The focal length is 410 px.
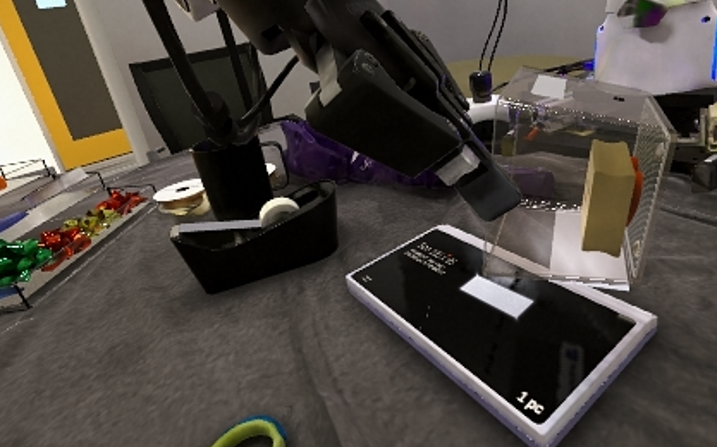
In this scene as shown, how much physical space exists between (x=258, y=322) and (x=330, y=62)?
27.3 centimetres

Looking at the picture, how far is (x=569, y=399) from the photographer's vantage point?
225mm

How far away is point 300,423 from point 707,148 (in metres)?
0.51

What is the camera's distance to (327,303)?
1.191 feet

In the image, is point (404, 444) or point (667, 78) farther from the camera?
point (667, 78)

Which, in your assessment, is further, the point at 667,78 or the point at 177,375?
the point at 667,78

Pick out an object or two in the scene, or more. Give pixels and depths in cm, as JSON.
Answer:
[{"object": "black tape dispenser", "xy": [315, 232], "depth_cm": 41.3}, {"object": "clear box", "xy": [583, 224], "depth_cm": 18.7}]

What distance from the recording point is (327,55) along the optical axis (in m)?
0.14

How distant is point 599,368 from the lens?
0.23 meters

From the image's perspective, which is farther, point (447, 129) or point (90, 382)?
point (90, 382)

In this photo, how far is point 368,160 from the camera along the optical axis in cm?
57.0

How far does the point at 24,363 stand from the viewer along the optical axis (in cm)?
38.5

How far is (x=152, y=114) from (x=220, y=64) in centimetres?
32.3

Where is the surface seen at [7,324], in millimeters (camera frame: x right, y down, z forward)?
(-340, 91, 448)

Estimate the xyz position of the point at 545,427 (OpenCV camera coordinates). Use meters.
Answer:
(0.094, 0.098, 0.216)

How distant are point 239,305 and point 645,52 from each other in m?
0.55

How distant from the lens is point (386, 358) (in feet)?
0.99

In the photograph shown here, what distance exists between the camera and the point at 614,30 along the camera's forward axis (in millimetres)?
491
